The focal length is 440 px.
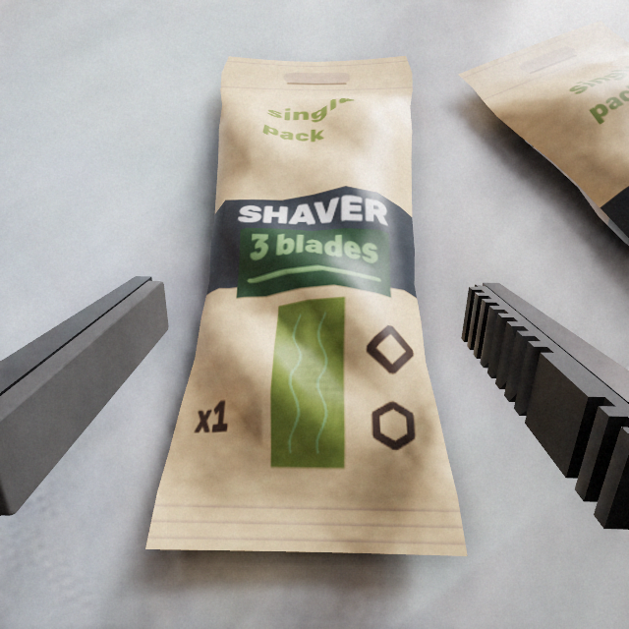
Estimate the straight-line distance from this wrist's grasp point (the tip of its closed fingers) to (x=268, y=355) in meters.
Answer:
0.01

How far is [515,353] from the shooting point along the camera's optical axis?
7.1cm

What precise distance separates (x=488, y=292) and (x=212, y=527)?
0.07 meters

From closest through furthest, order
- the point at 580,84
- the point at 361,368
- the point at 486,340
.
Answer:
the point at 486,340
the point at 361,368
the point at 580,84

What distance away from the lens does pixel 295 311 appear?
106 mm

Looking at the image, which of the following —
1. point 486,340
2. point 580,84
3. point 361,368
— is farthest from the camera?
point 580,84

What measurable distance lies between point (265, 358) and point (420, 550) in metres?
0.05

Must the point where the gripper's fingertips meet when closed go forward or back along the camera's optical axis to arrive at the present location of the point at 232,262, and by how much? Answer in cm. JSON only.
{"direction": "forward", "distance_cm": 1.8}

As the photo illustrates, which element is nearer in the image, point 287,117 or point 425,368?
point 425,368

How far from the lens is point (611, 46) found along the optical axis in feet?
0.52

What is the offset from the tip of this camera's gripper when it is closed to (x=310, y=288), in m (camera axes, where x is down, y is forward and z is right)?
(-0.005, 0.008, -0.001)

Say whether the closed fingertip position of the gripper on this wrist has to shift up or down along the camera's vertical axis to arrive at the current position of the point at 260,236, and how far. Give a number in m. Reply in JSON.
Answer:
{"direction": "up", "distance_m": 0.019}

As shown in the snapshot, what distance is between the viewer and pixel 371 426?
97 mm

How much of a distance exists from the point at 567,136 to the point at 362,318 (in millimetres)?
92

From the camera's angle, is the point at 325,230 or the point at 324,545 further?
the point at 325,230

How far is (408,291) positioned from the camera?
0.11m

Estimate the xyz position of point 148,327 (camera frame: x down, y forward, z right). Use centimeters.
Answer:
(0.3, 8.6, -3.3)

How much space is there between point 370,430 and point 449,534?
2.6cm

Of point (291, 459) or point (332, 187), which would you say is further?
point (332, 187)

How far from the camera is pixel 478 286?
0.09m

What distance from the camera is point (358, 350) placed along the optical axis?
103mm

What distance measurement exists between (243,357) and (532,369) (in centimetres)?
5.8

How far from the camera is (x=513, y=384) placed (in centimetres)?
7.1

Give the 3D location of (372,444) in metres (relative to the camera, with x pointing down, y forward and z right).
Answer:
(0.028, 0.096, 0.013)

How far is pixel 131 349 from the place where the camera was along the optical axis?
0.257 feet

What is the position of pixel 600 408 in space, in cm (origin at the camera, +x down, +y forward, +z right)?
(1.1, 5.0, 3.2)
